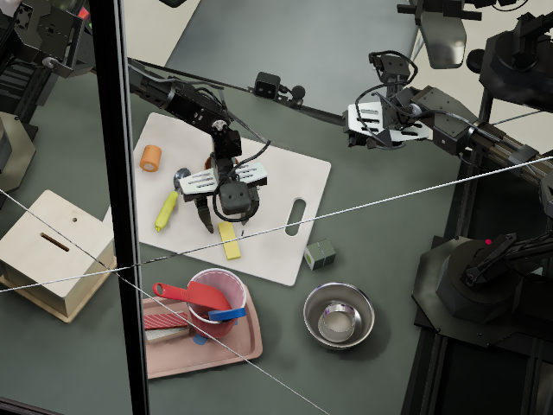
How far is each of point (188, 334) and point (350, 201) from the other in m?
0.41

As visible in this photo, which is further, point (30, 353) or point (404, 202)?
point (404, 202)

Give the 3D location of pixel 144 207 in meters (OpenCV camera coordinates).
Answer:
(-0.241, 0.001, 1.887)

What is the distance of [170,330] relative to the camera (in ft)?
5.74

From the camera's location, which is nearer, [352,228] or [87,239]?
[87,239]

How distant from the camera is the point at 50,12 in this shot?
1575 mm

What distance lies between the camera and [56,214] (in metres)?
1.75

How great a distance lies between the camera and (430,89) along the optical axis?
1601 mm

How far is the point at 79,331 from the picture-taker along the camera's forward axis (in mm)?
1759

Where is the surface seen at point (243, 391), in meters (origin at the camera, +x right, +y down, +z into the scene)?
(-0.056, 0.307, 1.728)

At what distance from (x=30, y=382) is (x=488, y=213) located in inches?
34.92

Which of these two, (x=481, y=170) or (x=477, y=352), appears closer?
(x=477, y=352)

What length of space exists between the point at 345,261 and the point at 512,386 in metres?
0.36

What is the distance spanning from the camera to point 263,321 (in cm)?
179.7

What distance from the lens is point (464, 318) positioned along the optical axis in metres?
1.80

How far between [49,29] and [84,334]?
0.52m

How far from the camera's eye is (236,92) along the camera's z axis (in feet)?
6.71
